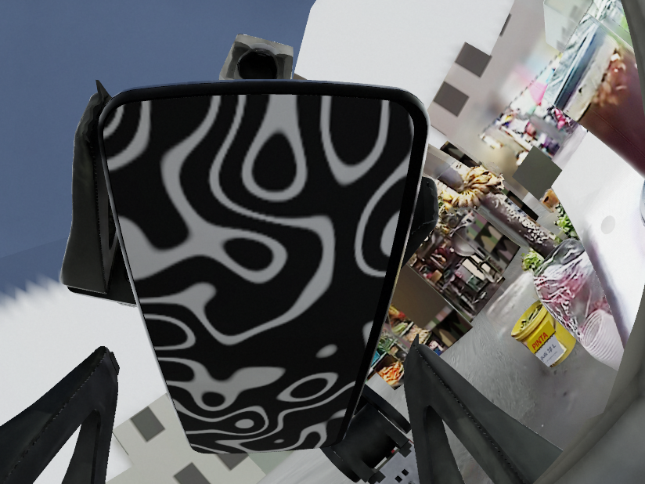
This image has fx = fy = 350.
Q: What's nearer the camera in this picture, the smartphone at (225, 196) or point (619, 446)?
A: point (619, 446)
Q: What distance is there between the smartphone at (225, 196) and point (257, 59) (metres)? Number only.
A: 0.131
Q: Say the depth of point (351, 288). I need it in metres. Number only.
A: 0.093
